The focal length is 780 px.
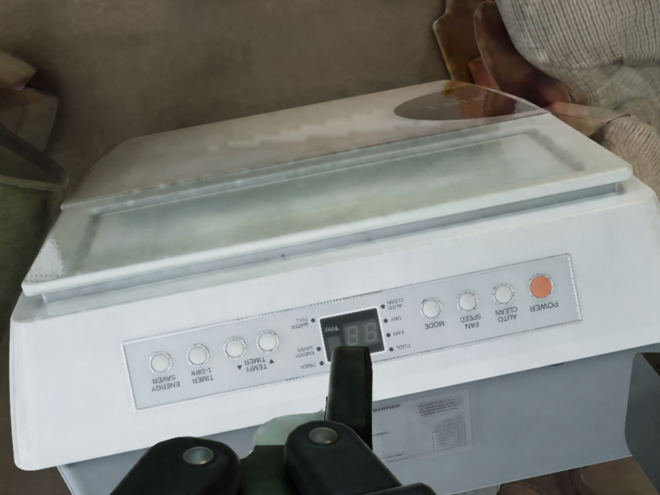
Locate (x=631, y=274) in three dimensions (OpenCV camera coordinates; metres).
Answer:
(0.210, 0.019, 0.541)

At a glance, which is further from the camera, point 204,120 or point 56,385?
point 204,120

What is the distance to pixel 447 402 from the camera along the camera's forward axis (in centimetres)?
56.6

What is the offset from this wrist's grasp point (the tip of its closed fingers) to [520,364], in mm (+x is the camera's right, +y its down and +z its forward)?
(96, 51, 371)

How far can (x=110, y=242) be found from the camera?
23.09 inches

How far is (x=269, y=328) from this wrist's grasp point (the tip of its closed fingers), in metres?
0.37

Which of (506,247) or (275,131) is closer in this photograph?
(506,247)

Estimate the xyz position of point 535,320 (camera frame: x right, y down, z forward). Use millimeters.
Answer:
(142, 50, 539)

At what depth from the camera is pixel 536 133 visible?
2.138 ft

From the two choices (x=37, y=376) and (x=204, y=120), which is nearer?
(x=37, y=376)

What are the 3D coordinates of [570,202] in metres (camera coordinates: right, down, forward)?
(0.172, -0.033, 0.558)

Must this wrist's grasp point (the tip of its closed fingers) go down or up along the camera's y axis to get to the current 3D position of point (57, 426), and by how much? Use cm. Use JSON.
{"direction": "down", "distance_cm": 9.1}

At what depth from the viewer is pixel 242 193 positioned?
64.0 centimetres

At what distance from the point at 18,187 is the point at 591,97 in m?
0.62

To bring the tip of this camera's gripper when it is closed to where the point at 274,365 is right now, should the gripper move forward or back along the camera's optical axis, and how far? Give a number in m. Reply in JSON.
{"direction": "forward", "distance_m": 0.363}

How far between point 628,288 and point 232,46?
88.4cm

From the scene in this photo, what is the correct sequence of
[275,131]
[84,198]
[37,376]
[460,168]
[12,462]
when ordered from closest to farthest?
[37,376], [460,168], [84,198], [275,131], [12,462]

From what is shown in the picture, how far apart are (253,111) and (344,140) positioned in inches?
23.31

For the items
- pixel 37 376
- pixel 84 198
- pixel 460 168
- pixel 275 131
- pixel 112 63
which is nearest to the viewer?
pixel 37 376

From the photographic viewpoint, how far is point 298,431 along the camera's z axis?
119mm

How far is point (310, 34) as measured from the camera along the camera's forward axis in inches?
50.03

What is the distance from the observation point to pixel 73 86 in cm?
125.8

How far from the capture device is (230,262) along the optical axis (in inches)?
21.57

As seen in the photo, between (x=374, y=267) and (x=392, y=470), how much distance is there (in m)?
0.17

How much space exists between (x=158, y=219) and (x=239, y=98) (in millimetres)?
704

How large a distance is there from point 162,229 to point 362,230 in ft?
0.52

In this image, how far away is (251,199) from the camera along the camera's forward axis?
24.55 inches
